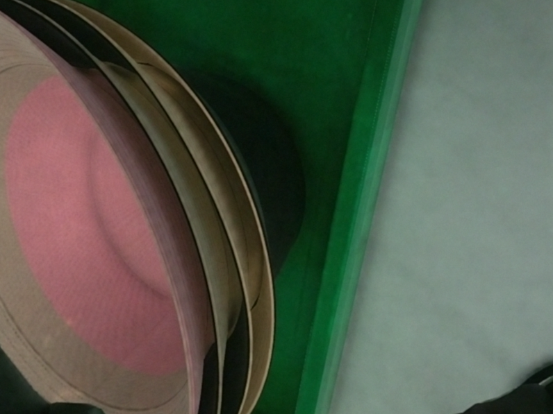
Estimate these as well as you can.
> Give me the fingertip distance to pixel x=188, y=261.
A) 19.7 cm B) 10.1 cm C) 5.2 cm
B) 10.1 cm
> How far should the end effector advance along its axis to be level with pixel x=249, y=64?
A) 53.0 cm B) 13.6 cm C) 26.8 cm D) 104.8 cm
C) 26.8 cm
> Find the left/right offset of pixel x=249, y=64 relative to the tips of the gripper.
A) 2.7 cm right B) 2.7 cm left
A) 2.7 cm right
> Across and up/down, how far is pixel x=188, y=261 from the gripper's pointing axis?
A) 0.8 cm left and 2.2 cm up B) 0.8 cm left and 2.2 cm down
B) 0.8 cm left and 2.2 cm down
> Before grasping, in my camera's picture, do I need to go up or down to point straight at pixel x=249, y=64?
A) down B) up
B) up
